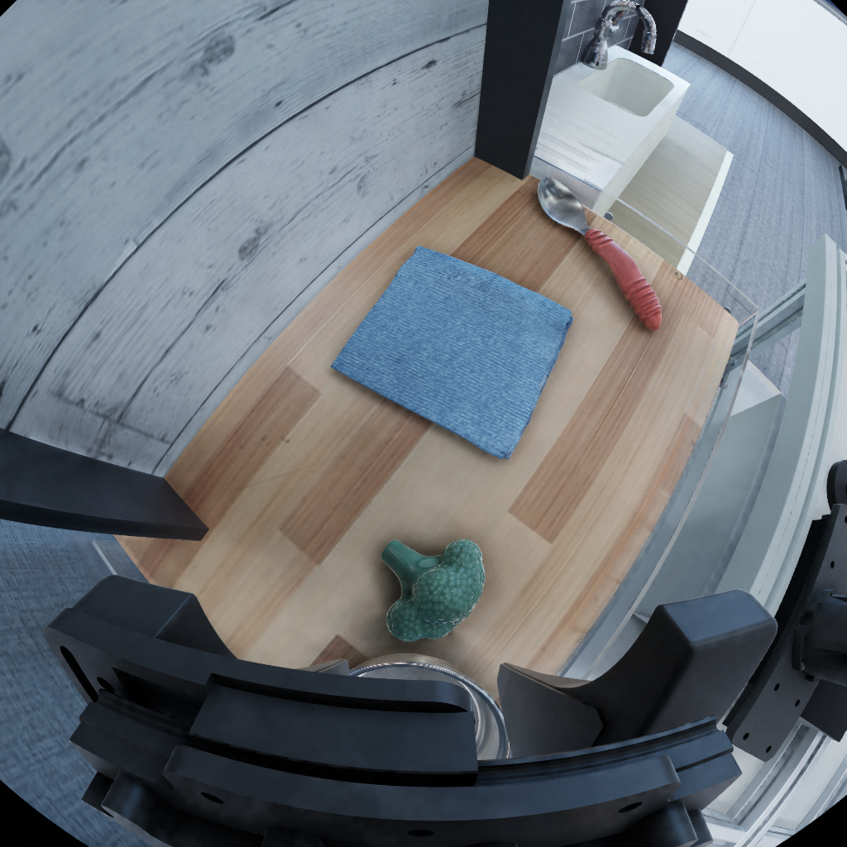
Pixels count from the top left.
The blue folded cloth is approximately 11 centimetres in width.
Ranking the blue folded cloth and the green vegetable by depth, the farther comes out as the blue folded cloth.
